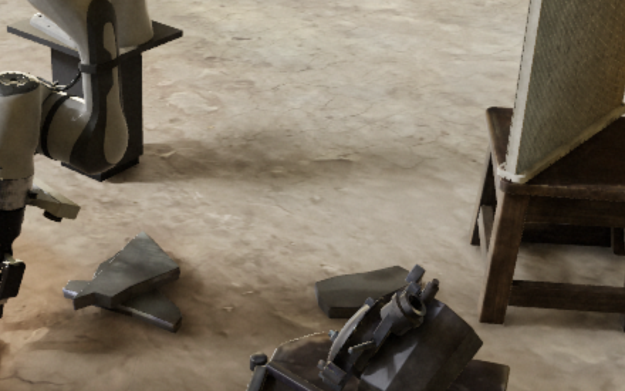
### Estimate the distance from the camera to the small wooden stool at (608, 198).
1.71 m.

### Say the depth of the point at (580, 71).
1.76 m.

### What depth does the camera see the point at (263, 142) at?
2.36 m.

### How far is the point at (472, 54) from the small wooden stool at (608, 198)?
1.19 m.

### dist the point at (263, 142) to the point at (252, 134)?
0.04 m.

